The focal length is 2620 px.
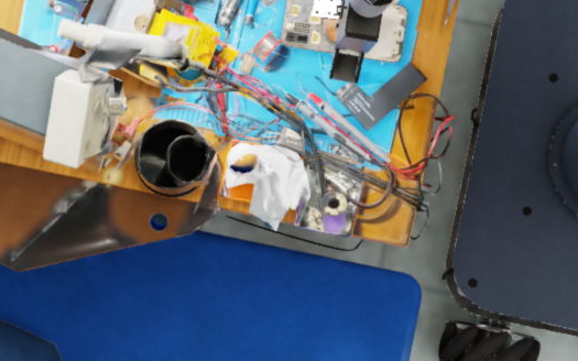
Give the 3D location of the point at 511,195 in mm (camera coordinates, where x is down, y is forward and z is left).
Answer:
(20, 3580, -304)

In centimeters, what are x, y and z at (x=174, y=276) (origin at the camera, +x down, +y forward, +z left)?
(12.8, 347.9, 15.2)

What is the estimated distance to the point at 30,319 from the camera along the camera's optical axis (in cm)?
347.0

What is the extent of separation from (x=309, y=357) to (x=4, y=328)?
0.406 meters

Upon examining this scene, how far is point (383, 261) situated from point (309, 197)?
0.606 m

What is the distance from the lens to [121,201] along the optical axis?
10.635 feet

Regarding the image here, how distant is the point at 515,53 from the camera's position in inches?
141.74

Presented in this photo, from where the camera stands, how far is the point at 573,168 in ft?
11.439

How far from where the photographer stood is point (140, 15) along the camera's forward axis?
3.164 meters

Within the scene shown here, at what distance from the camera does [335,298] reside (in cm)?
348.0

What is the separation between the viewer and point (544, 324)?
369.8cm

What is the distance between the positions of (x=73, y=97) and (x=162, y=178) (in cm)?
27.5

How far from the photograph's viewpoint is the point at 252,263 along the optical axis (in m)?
3.483

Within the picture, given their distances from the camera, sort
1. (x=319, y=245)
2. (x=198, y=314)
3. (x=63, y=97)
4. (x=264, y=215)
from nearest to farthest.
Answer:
(x=63, y=97) → (x=264, y=215) → (x=198, y=314) → (x=319, y=245)

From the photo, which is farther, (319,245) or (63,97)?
(319,245)

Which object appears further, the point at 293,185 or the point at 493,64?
the point at 493,64

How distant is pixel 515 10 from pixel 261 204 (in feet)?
1.940
